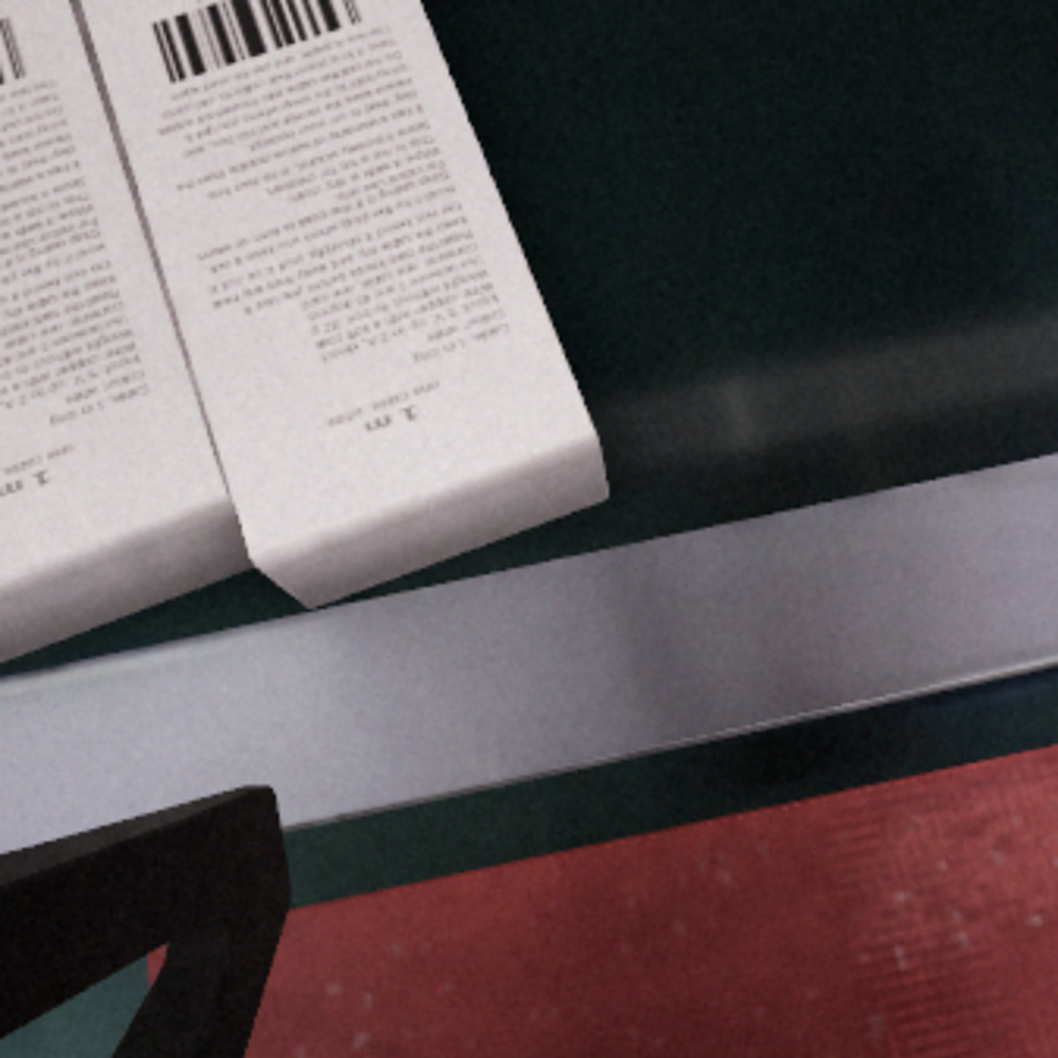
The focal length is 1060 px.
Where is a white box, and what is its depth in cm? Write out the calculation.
Pixel: (221, 1)
Opposite edges: (157, 254), (482, 153)
Size in the image = √((482 − 157)² + (254 − 153)²) = 340 px
Actual size ≈ 6.2 cm
Distance = focal length × actual size ÷ size in the image = 1060 × 6.2 ÷ 340 = 19.3 cm
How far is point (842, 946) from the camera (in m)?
0.177
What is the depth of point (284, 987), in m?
0.177
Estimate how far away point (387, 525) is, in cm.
18.4
